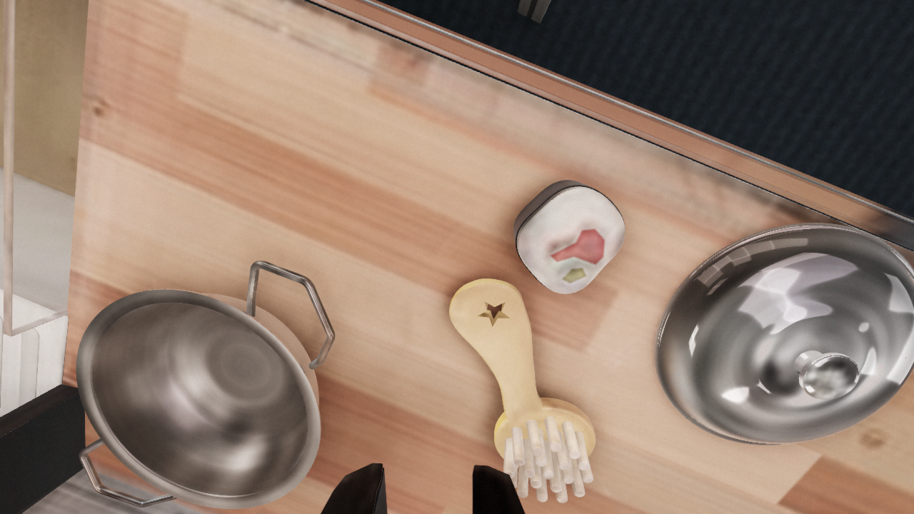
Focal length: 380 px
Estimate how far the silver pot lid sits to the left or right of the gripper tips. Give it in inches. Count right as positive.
5
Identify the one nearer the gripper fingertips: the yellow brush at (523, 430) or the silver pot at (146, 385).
yellow brush
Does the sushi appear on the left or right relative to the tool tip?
right
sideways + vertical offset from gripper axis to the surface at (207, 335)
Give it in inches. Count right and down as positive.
[-4, -1]
